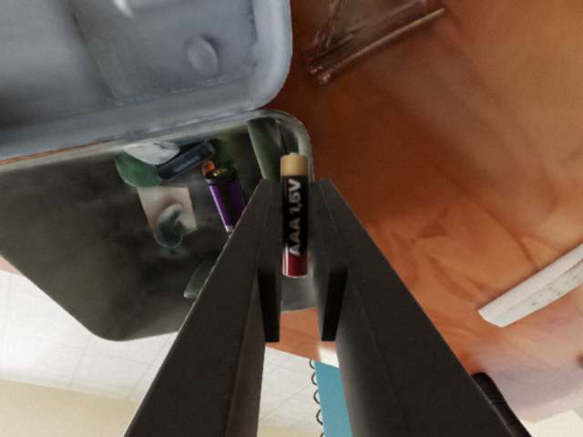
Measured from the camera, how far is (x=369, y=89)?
141 mm

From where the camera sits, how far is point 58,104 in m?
0.096

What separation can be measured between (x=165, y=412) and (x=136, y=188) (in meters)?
0.179

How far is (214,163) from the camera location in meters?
0.153

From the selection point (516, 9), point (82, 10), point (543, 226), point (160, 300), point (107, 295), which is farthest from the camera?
point (543, 226)

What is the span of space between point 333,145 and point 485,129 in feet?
0.392

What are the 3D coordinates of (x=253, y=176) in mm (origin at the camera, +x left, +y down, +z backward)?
(30, -34, -160)

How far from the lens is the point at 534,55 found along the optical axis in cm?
13.8

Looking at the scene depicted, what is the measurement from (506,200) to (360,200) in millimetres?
142

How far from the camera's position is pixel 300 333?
0.274 metres

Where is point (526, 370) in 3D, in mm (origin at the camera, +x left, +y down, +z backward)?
(-435, 281, -378)

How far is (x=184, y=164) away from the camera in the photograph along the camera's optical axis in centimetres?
14.1

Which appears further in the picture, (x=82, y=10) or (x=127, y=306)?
(x=127, y=306)

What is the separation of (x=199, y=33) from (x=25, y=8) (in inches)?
2.44

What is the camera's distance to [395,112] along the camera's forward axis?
14.9 centimetres

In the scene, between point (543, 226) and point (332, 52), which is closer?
point (332, 52)

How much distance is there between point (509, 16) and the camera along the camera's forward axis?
12.7cm
